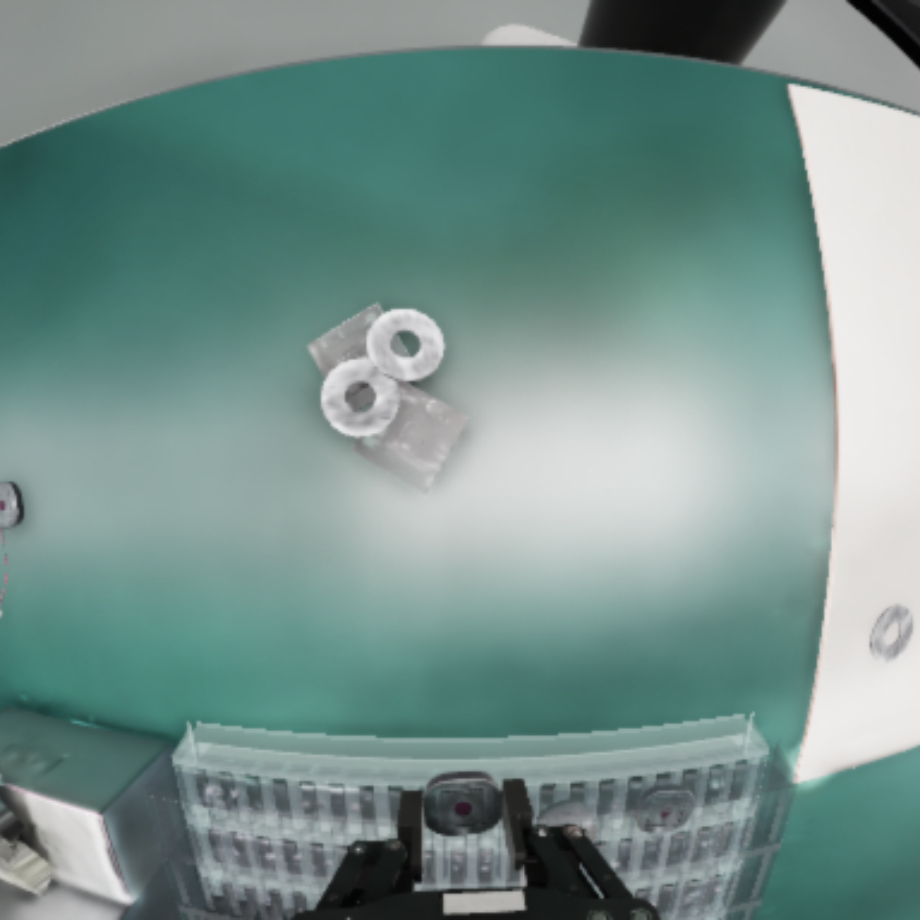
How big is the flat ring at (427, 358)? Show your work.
True size ~ 3.3 cm
Edges: (366, 345), (442, 345)
Size in the image = 442 - 366 = 76 px
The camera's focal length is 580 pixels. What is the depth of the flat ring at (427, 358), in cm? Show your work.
Distance = focal length * true size / size in the image = 580 * 3.3 / 76 = 25.2 cm
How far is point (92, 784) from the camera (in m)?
0.213
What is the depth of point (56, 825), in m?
0.192
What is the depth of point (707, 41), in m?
0.280
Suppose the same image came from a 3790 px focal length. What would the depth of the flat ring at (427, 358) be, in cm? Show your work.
Distance = focal length * true size / size in the image = 3790 * 3.3 / 76 = 164.6 cm
